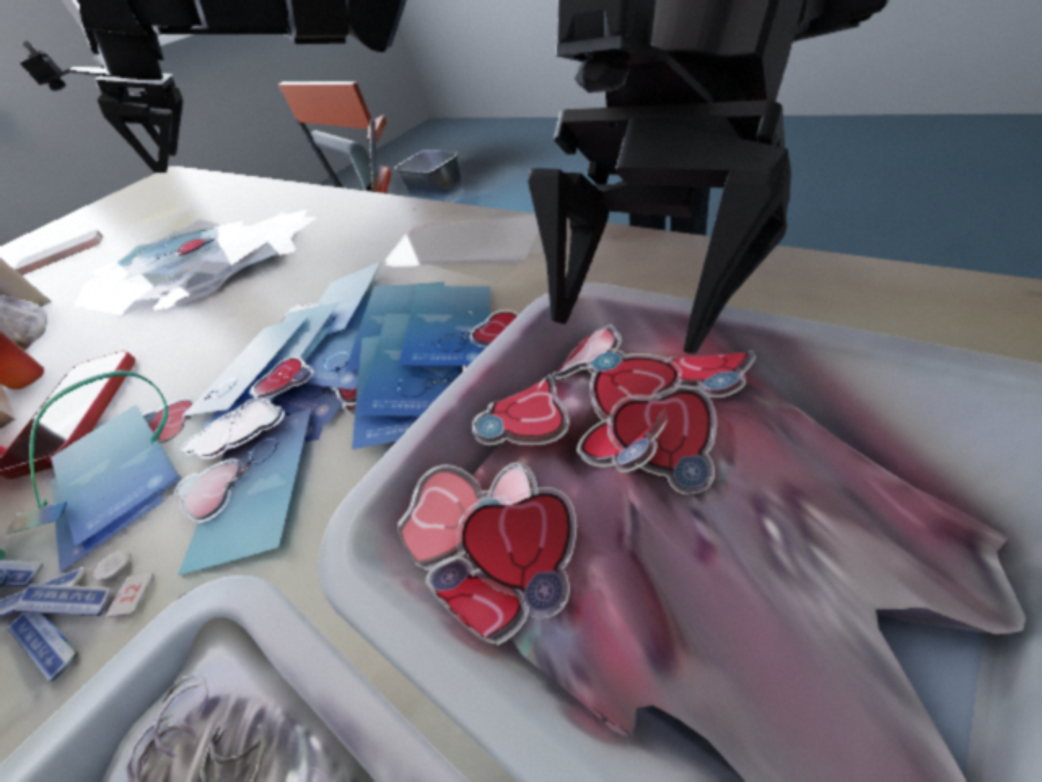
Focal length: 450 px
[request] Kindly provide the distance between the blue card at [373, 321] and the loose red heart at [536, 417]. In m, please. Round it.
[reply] Looks like 0.27 m.
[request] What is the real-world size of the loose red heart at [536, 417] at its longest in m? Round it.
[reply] Estimated 0.05 m.
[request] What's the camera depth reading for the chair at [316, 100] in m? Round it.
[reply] Somewhere near 1.45 m.
